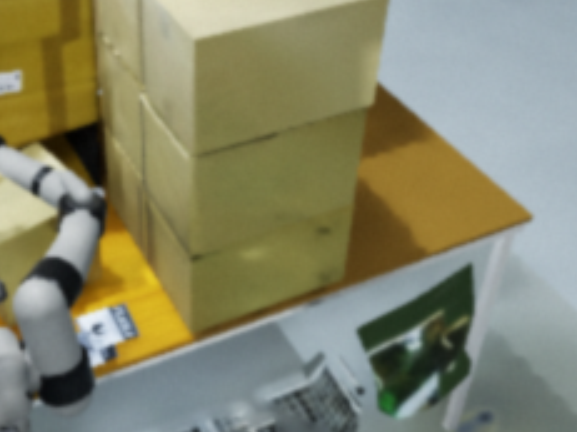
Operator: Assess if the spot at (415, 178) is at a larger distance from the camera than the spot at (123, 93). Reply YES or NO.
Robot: YES.
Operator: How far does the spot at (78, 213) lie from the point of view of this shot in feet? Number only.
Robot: 5.1
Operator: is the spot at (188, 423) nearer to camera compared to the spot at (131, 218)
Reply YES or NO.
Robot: NO.
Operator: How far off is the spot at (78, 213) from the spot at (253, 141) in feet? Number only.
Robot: 1.3
